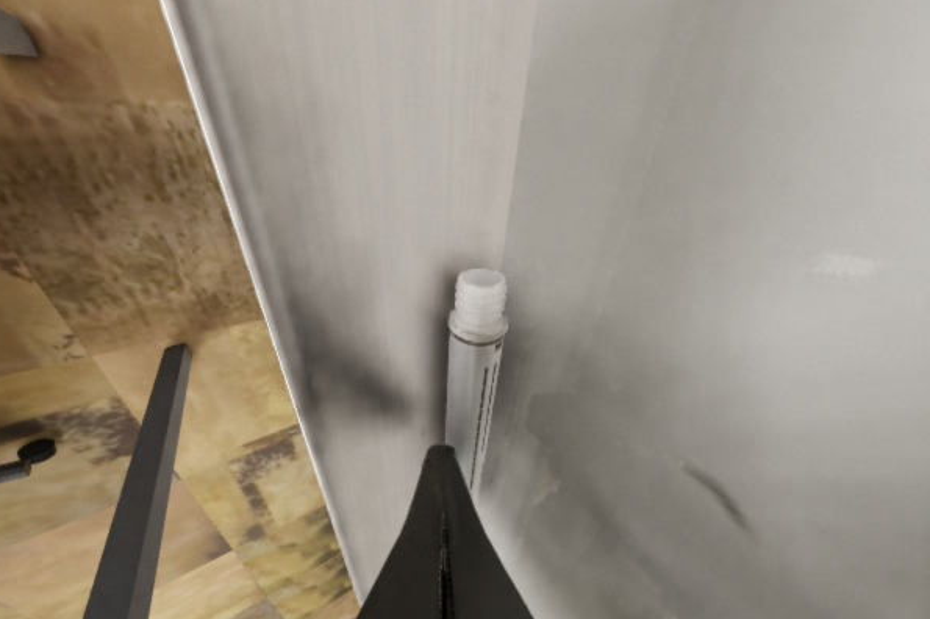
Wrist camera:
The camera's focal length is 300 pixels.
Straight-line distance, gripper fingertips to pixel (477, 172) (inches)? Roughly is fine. I estimate 3 in.
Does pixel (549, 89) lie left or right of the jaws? I'm going with right.
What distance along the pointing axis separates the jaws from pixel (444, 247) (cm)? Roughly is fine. About 1 cm along the axis.
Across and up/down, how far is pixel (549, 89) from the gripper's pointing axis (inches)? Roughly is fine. It's 1 in right and 4 in up.
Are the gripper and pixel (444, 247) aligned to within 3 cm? Nope.
